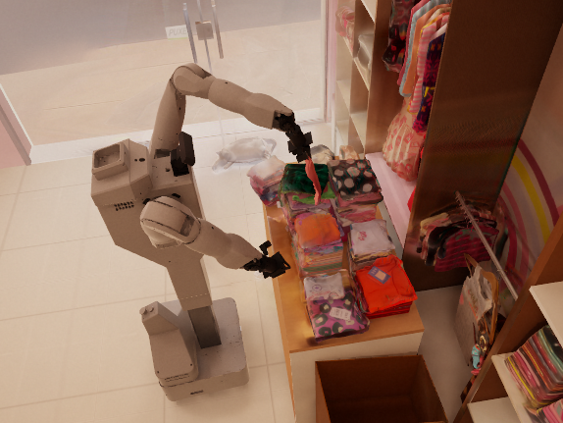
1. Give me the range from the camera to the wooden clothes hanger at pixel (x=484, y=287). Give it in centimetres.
About 226 cm.
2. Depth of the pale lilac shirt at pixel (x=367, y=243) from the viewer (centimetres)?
Roughly 224 cm.
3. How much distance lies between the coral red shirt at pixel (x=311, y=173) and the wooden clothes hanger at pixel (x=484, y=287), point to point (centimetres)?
Around 95 cm, point to point.
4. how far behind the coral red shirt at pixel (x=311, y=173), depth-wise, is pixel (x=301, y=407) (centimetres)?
Close to 53 cm.
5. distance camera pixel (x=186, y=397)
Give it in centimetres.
Looks like 294 cm.
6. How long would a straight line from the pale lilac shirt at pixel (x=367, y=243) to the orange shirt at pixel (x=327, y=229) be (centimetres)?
Looks like 19 cm.
